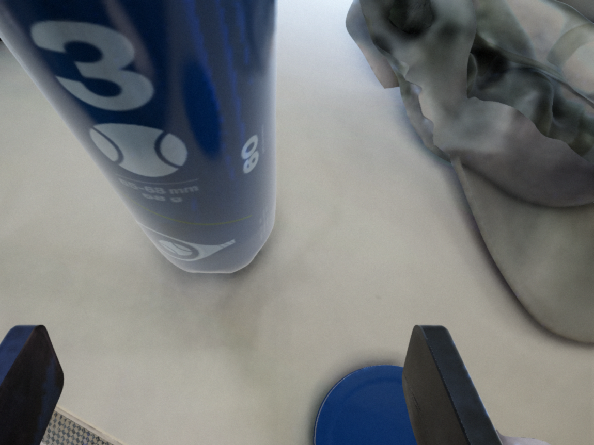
Q1. How far apart are the fingertips and the spot at <530, 3>? Tell me briefly.
A1. roughly 26.3 cm

Q2. Distance, please: fingertips to the spot at <499, 93>. Tell me briefly.
A2. 26.0 cm from the fingertips.

Q3. If you want to line up with the spot at <593, 275>, is it a left or a right move? Tell me briefly.
A3. Right, no doubt.

Q4. how far do the fingers have to go forward to get to the spot at <593, 275>
Tell me briefly.
A4. It's 10.6 cm.

